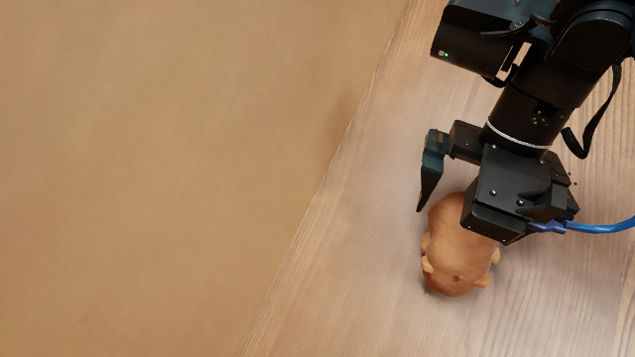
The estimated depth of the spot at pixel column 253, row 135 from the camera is 0.383 m.
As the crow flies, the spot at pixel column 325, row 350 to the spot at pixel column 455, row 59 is 0.351 m.
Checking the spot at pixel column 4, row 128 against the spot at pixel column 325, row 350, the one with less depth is the spot at pixel column 4, row 128.
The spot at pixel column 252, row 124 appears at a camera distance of 0.377 m.
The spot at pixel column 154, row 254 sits 0.313 m from the camera.
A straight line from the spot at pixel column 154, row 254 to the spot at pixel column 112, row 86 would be 0.147 m long.
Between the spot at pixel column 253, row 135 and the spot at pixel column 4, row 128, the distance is 0.212 m.
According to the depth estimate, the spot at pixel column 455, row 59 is 0.303 m from the camera.
